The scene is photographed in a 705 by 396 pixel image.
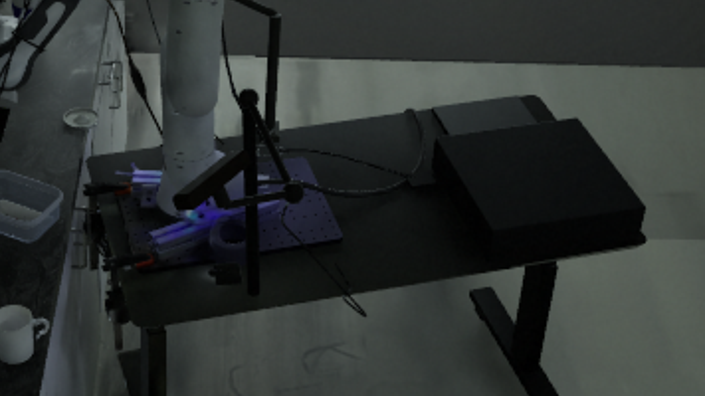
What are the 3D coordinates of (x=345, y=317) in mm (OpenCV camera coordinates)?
(-20, 337, 4034)

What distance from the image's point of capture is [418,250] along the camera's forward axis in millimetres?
3119

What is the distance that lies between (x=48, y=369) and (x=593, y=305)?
1.869 m

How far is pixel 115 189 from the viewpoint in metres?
3.179

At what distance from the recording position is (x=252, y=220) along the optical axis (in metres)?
2.842

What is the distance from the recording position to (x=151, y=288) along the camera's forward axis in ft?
9.744

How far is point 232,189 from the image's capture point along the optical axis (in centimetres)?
306.9

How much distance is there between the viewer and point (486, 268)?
308.6 cm

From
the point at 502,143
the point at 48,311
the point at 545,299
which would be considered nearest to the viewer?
the point at 48,311

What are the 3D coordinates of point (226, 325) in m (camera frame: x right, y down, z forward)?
(-0.351, 0.356, 3.975)

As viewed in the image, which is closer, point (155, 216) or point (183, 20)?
point (183, 20)

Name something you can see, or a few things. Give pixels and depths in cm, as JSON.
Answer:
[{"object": "white cup", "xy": [16, 343], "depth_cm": 255.0}, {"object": "clear rectangular plastic container", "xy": [14, 200], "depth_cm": 296.3}]

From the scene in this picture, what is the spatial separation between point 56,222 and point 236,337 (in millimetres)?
1114

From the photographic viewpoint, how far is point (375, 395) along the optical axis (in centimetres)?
379.8

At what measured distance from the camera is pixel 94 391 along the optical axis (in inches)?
147.16

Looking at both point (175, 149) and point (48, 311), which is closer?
point (48, 311)

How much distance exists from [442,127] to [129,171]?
769mm

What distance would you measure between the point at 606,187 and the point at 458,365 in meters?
0.909
